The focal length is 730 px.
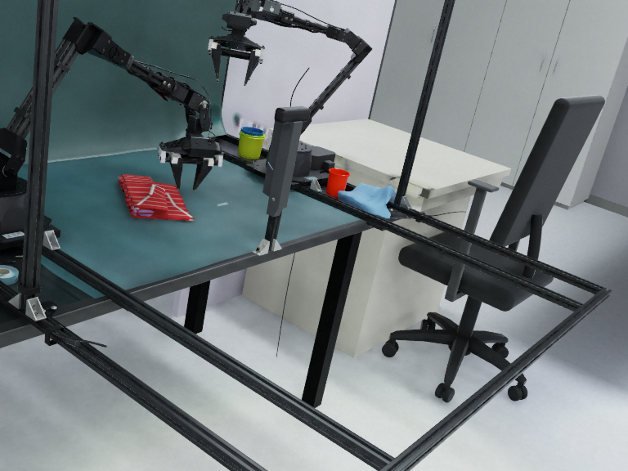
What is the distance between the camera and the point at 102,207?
5.539ft

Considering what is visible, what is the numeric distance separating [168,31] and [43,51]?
1.168 m

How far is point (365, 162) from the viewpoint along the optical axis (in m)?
2.603

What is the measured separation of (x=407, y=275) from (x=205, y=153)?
4.559ft

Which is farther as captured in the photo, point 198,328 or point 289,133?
point 198,328

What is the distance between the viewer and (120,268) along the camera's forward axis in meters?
1.417

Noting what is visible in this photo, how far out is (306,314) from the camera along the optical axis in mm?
2855

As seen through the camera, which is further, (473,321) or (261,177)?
(473,321)

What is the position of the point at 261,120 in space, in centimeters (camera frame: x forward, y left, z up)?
(273.2, 19.7, 42.9)

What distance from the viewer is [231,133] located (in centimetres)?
262.4

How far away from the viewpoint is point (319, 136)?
283.2 centimetres

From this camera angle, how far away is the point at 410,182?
2.467 meters

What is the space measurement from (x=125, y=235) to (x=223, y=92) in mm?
991

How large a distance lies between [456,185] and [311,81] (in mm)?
737

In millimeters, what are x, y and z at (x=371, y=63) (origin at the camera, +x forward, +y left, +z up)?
(3187, -251, 750)

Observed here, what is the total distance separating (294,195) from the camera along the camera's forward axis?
6.707 ft

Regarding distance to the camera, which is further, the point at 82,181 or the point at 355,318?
the point at 355,318
